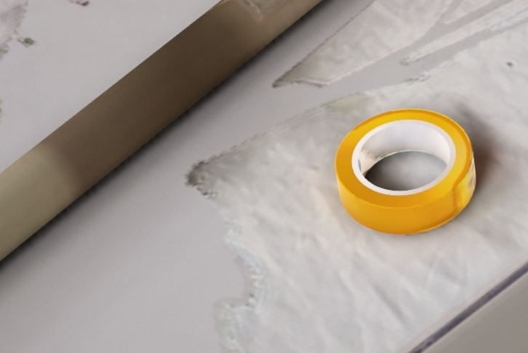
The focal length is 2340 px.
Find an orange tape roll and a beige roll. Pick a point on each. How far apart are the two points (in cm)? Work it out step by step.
Orange tape roll: at (397, 214), depth ~ 79.2 cm
Beige roll: at (5, 214), depth ~ 79.7 cm
Difference in the image plane ~ 13.3 cm
Depth difference = 79.7 - 79.2 = 0.5 cm
Straight-line distance = sqrt(difference in the image plane**2 + depth difference**2) = sqrt(13.3**2 + 0.5**2) = 13.3 cm
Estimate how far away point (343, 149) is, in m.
0.814
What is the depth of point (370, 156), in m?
0.822
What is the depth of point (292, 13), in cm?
87.3
